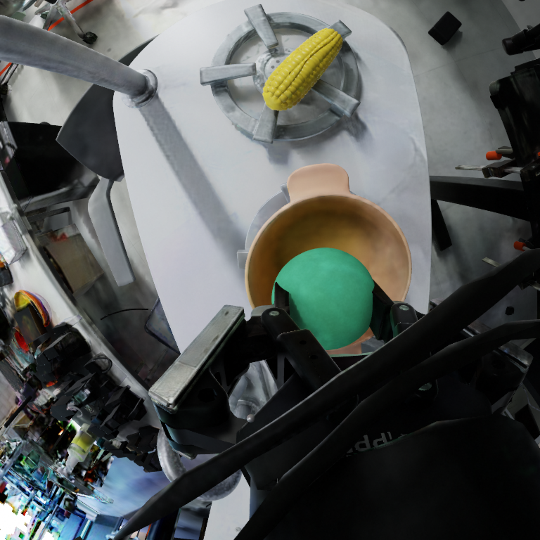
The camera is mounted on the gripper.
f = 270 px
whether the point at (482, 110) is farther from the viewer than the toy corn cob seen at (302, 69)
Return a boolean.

true

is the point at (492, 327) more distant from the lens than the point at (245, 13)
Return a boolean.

true

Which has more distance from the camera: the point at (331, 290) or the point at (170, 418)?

the point at (331, 290)

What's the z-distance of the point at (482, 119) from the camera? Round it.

35 in

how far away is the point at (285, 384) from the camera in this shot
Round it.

3 in

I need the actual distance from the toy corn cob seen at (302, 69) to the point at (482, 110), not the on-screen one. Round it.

54 in

